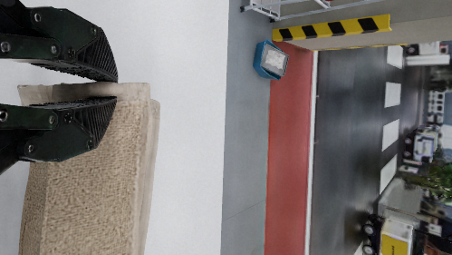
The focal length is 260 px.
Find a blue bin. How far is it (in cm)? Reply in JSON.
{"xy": [271, 67], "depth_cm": 193.8}
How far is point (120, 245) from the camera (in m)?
0.225
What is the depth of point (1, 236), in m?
0.252
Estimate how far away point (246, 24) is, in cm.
182.8
